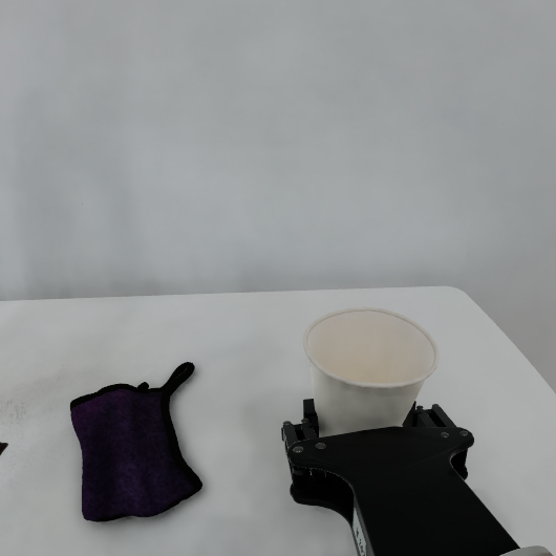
Of point [247, 264] and the paper cup at [367, 348], the camera is closer to the paper cup at [367, 348].
Seen from the camera, point [135, 311] lies at a depth of 400 mm.
The camera is separated from point [434, 8] by 265 mm.
Point [512, 290] and point [140, 7] differ in depth, and the closer of them is point [140, 7].
From where the picture was taken, point [131, 18] is about 287 mm away.
Taking depth into account, point [218, 270] and point [434, 8] are 498 mm apart.
A straight line from the paper cup at [367, 348] to point [135, 311] would be 335 mm long.
